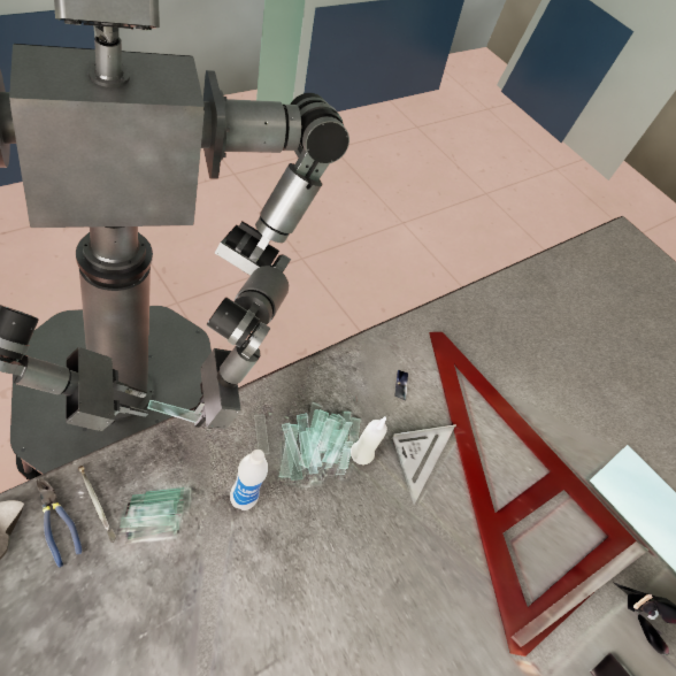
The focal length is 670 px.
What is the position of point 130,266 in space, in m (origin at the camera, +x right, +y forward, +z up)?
(-0.462, 1.498, 0.161)

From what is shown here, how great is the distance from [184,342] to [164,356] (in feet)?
0.272

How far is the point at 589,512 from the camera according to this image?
66.77 inches

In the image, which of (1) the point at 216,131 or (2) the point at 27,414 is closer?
(1) the point at 216,131

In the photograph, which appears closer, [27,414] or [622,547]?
[622,547]

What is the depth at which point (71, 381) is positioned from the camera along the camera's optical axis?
1245mm

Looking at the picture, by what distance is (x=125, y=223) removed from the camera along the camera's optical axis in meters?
1.366

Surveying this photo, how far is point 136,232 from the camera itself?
57.93 inches

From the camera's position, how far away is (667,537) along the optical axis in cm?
170.8

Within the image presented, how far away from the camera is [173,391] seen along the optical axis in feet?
6.674

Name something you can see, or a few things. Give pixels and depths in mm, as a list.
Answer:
- cream squeeze glue bottle (366, 455): 1613 mm

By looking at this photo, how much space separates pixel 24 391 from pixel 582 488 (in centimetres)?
154.2

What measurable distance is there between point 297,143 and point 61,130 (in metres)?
0.443

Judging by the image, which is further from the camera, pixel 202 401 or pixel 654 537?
pixel 654 537

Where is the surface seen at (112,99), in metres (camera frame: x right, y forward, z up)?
(-0.389, 1.140, 0.411)

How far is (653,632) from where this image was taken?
1.535 meters

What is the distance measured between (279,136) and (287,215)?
0.162m

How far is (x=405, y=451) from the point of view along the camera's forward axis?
1.683 metres
